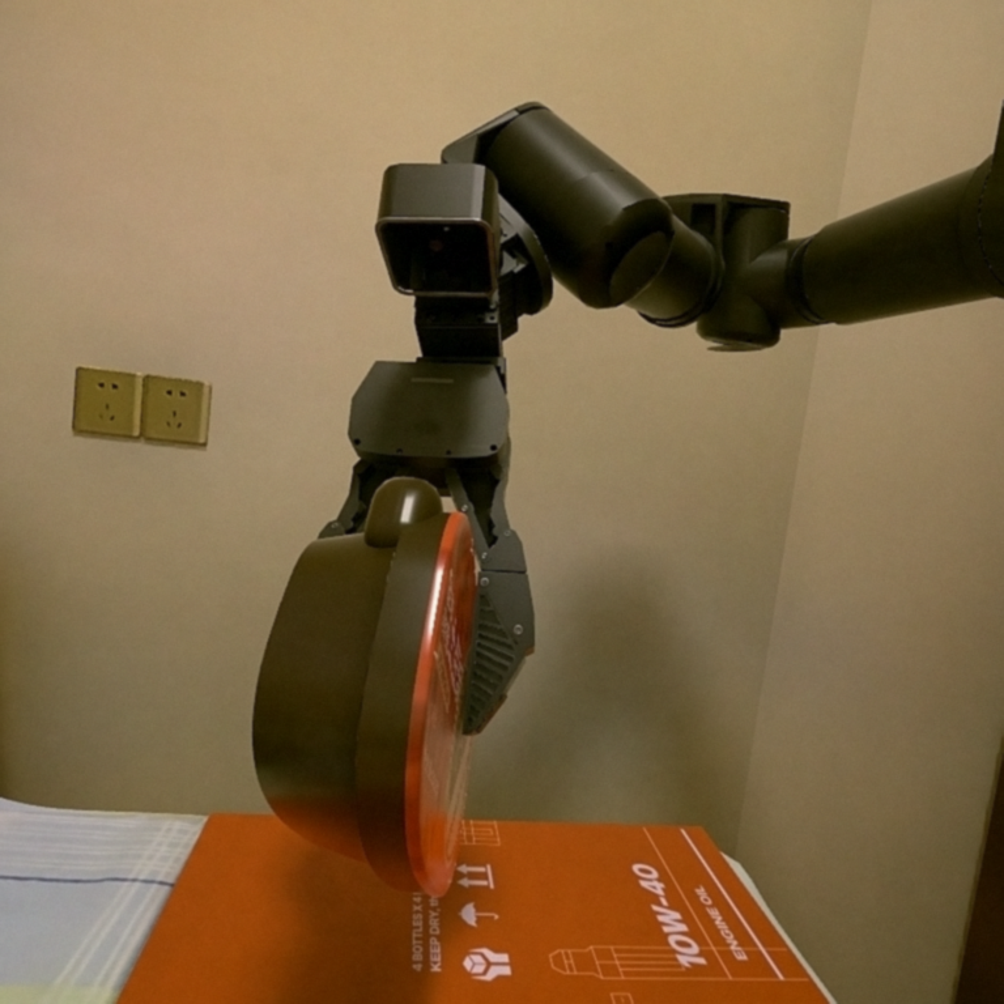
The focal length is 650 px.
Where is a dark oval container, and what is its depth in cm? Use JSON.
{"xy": [384, 630], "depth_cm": 19.0}
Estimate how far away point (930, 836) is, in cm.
112.8
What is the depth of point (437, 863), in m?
0.240
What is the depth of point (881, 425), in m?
1.029
